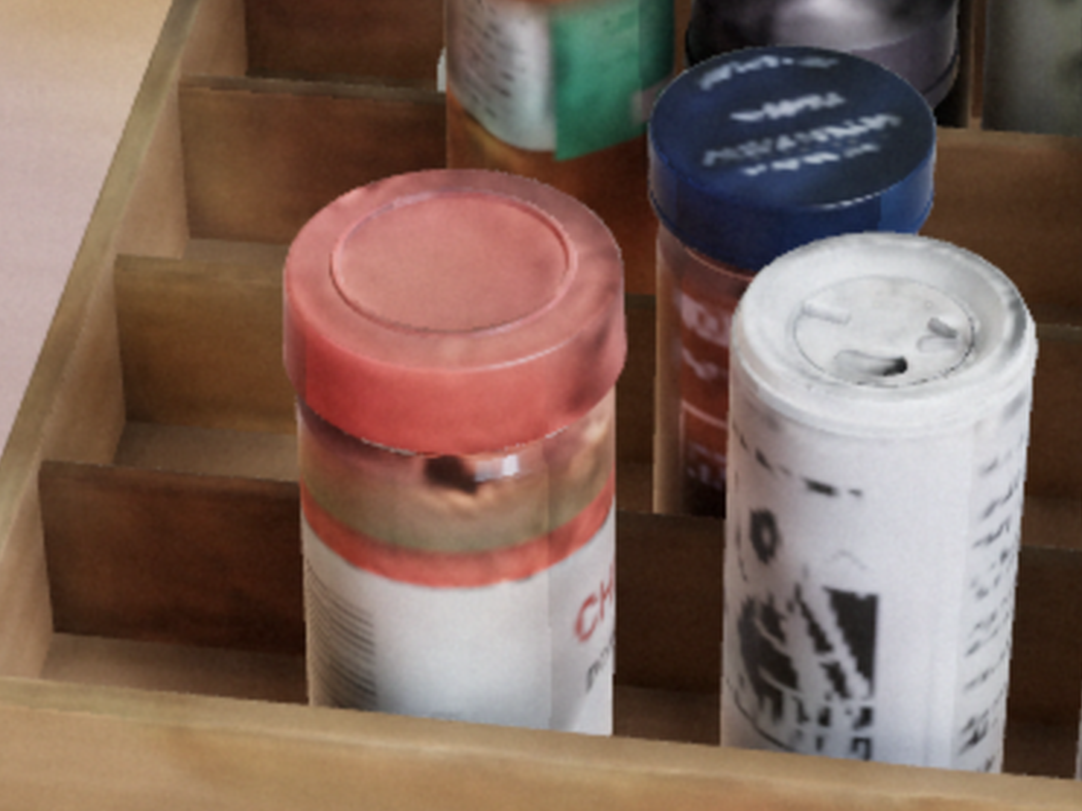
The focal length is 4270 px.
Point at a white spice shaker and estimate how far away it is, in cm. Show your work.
Position in the image: (937, 409)
Endpoints: (726, 485), (1020, 509)
Apparent span = sqrt((1020 - 726)^2 + (509 - 485)^2) = 295 px
Actual span: about 4.8 cm
Distance from the camera = focal length * actual span / apparent span = 4270 * 4.8 / 295 = 69.5 cm
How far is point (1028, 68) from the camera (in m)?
0.865
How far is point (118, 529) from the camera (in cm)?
78.5
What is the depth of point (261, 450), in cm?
84.6
